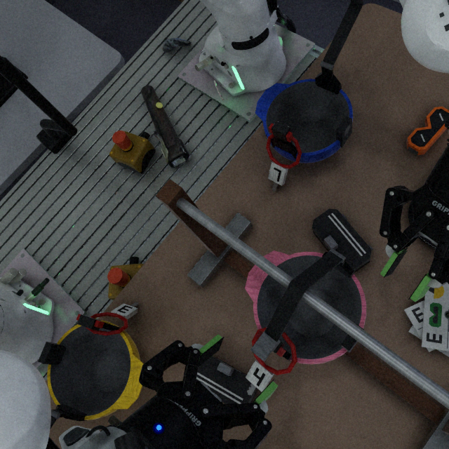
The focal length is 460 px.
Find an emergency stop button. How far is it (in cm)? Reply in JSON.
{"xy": [130, 146], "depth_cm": 106.2}
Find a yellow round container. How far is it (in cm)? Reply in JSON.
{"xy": [91, 393], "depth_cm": 80.9}
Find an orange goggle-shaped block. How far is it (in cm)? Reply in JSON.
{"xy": [438, 119], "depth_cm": 81.7}
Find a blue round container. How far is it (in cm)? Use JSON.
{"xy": [330, 108], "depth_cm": 86.9}
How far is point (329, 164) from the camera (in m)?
0.87
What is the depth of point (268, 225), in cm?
85.5
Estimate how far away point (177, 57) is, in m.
1.21
